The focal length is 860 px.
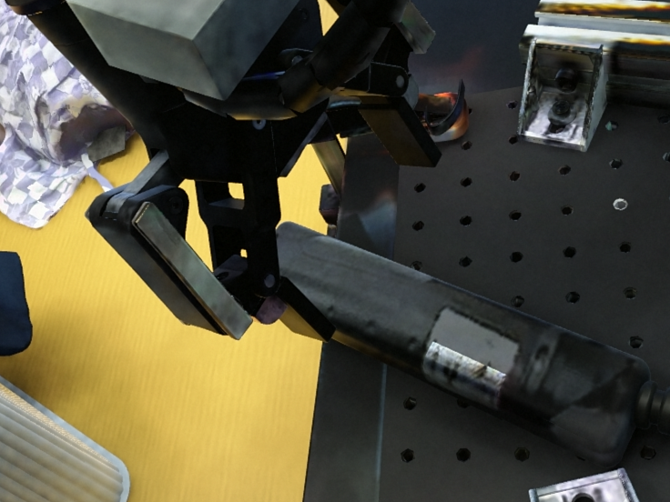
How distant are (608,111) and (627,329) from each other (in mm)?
131

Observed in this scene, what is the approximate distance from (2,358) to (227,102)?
0.506m

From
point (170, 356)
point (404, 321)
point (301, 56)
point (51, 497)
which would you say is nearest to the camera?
point (301, 56)

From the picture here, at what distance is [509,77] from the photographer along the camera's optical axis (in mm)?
515

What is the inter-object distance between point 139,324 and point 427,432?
293 mm

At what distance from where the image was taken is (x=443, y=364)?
1.245 ft

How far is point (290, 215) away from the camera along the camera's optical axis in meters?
0.633

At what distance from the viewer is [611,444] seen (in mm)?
342

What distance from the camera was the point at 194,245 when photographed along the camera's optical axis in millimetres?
647

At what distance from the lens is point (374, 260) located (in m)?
0.422

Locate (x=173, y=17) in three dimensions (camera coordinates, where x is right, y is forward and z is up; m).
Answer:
(-0.032, 0.170, 0.046)

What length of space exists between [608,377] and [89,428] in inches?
14.55

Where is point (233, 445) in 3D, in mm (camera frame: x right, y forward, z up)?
(-64, 544, -123)

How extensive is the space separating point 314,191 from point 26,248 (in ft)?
0.827

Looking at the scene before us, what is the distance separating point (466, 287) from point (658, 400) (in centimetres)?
11.2

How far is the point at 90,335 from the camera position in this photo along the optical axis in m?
0.631

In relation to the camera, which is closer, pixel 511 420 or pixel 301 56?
pixel 301 56

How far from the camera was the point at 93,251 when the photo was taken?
26.68 inches

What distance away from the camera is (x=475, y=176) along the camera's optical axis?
46.7cm

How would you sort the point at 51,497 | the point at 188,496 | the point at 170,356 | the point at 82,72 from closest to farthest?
the point at 82,72, the point at 51,497, the point at 188,496, the point at 170,356

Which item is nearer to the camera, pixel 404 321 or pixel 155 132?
pixel 155 132

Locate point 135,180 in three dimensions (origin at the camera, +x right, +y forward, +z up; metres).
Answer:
(-0.066, 0.280, 0.023)
